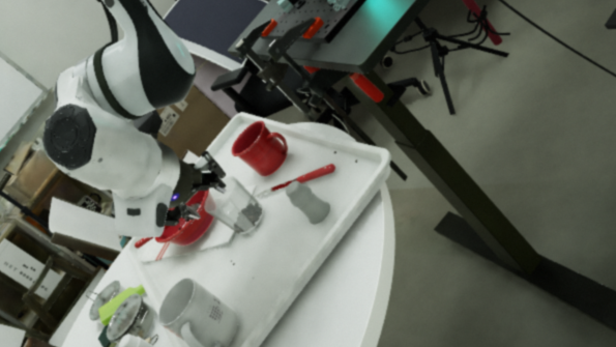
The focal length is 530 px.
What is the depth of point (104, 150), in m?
0.59
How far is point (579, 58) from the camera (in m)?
1.71
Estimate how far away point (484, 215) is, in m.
1.18
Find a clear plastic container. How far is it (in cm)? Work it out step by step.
Pixel: (243, 221)
Edge pixels: (221, 222), (250, 193)
Size in pixels = sqrt((250 - 221)^2 + (222 - 193)^2) = 41 px
True size: about 7.4 cm
Depth = focal length * true size / size in pixels = 530 * 7.4 / 41 = 95.7 cm
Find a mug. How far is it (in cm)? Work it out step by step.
Pixel: (181, 306)
Edge pixels: (166, 295), (229, 342)
Size in pixels = sqrt((229 - 166)^2 + (342 - 295)^2) = 79 px
True size: about 12.3 cm
Depth = focal length * true size / size in pixels = 530 * 12.3 / 79 = 82.5 cm
